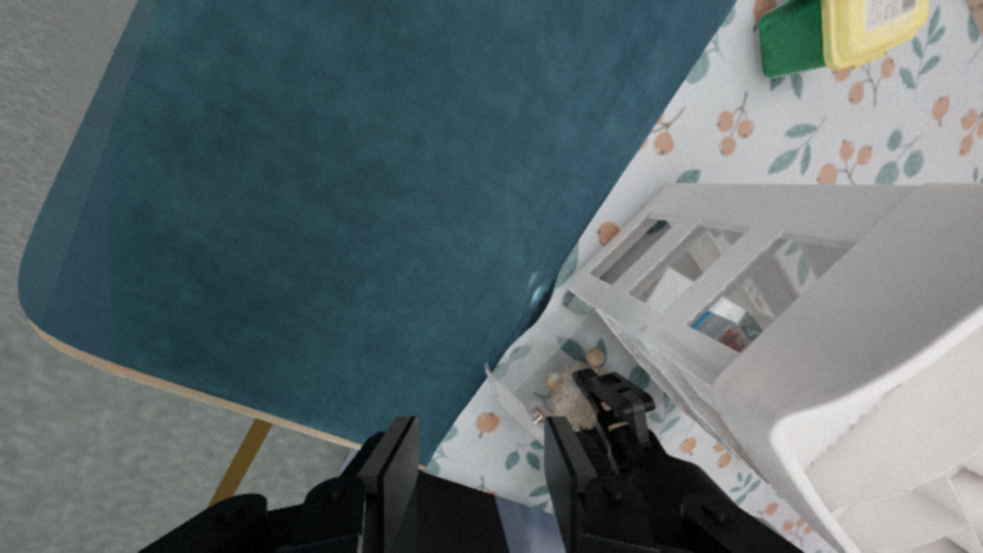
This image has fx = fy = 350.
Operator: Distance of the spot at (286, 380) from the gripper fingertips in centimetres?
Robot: 27.0 centimetres
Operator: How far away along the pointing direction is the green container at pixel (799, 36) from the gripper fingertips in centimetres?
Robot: 18.3 centimetres
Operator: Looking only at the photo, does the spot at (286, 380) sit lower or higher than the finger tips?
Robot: higher
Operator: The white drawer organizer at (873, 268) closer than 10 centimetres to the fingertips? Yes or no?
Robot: no
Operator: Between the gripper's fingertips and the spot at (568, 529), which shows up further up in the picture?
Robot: the gripper's fingertips
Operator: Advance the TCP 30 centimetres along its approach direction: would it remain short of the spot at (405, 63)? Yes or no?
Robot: no
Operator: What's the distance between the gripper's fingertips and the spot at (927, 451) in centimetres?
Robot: 22.8 centimetres
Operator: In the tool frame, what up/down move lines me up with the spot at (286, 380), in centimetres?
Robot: 4.1 centimetres down
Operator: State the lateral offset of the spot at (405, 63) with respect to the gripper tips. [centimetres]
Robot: 6.4 centimetres left
